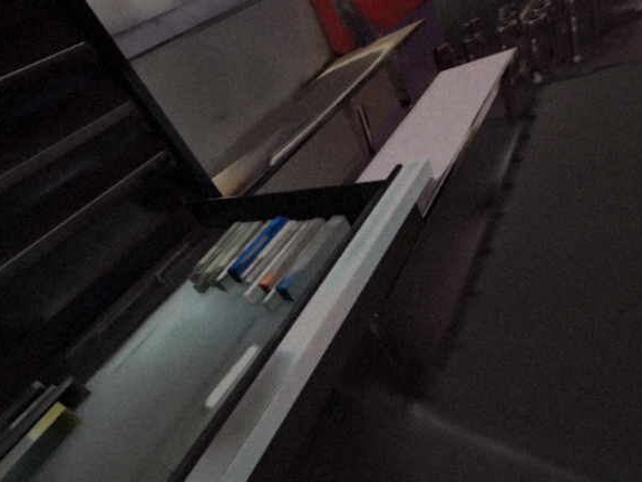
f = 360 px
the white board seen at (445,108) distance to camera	1258 mm
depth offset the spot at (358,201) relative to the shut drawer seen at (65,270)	-64 mm
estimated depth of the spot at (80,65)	439 mm
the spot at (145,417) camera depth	311 mm
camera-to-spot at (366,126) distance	1189 mm
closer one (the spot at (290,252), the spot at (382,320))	the spot at (290,252)
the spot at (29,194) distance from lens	403 mm
